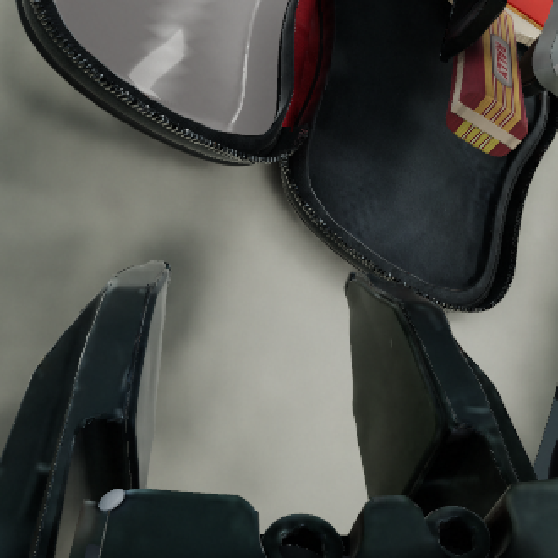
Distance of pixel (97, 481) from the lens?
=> around 0.060 metres
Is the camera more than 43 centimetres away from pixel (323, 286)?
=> no
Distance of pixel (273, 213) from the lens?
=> around 0.193 metres
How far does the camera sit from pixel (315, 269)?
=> around 0.191 metres
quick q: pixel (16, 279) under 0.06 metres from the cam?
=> no
